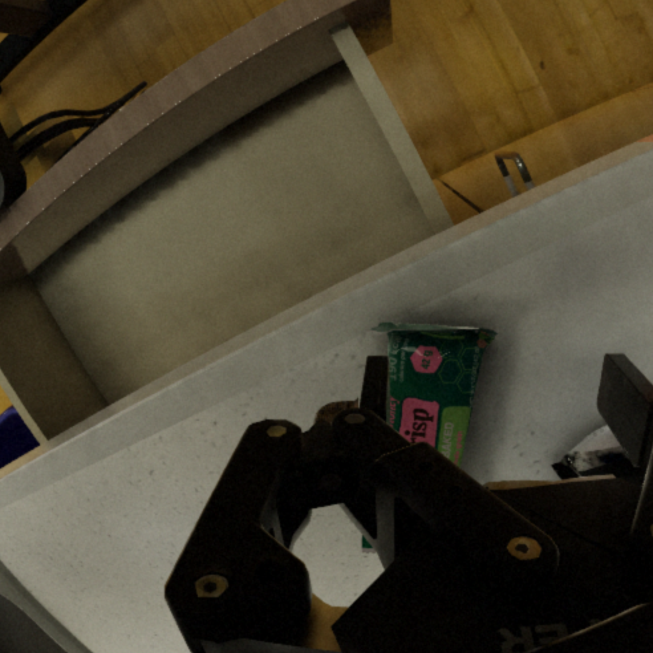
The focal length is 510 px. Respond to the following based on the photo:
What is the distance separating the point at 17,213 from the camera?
288 mm

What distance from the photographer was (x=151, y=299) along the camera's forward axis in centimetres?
42.8

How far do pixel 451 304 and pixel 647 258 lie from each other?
9.8 cm

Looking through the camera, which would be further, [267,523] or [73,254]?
[73,254]

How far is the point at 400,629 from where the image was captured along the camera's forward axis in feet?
0.215

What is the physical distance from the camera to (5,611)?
60.3 cm

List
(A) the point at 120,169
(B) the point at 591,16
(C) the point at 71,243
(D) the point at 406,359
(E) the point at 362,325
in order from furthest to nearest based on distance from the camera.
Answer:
1. (B) the point at 591,16
2. (C) the point at 71,243
3. (A) the point at 120,169
4. (E) the point at 362,325
5. (D) the point at 406,359

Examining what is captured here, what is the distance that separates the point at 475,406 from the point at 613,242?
104 mm

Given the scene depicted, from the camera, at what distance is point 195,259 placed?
0.411 metres

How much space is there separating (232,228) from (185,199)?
4.7 cm

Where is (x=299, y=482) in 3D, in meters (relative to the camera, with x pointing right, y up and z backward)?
(-0.007, -0.036, -0.116)

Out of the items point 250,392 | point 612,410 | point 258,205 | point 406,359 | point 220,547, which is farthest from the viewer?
point 258,205

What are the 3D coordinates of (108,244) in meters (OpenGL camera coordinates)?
(-0.192, 0.070, -0.417)

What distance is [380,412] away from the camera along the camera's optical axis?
12.8 centimetres

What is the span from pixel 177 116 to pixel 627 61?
1.036 m

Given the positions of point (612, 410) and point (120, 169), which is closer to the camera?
point (612, 410)

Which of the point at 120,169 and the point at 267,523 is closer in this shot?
the point at 267,523

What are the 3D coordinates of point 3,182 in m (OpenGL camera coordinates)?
(-0.205, 0.088, -0.269)

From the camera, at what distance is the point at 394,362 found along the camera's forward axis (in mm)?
218

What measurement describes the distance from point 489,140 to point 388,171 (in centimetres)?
72.5

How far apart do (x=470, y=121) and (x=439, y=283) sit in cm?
87.9

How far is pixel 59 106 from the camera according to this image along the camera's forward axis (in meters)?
1.070

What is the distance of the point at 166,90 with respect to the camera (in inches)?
9.92
